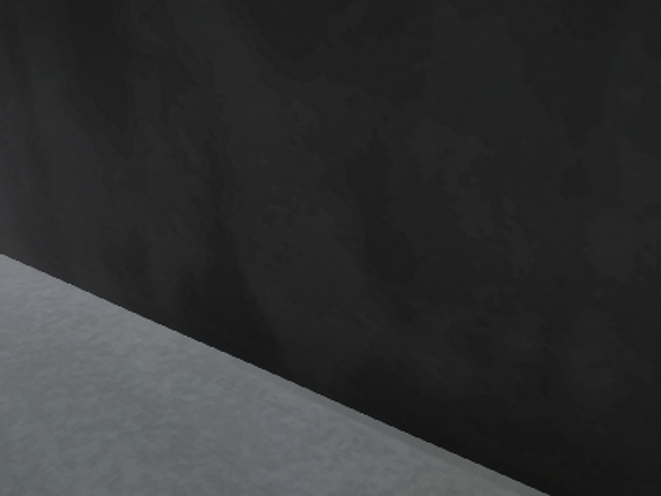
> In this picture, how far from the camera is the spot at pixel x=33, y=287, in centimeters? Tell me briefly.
Somewhere near 41.0 centimetres.
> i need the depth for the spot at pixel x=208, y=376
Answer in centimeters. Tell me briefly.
That's 34.3 centimetres.
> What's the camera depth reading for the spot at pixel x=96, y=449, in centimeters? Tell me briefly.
About 30.6 centimetres from the camera.
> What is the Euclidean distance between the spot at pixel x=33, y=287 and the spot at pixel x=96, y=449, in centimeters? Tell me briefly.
Just about 13.2 centimetres.
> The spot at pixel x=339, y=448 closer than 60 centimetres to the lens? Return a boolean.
true
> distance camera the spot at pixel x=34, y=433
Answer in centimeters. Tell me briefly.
That's 31.5 centimetres.
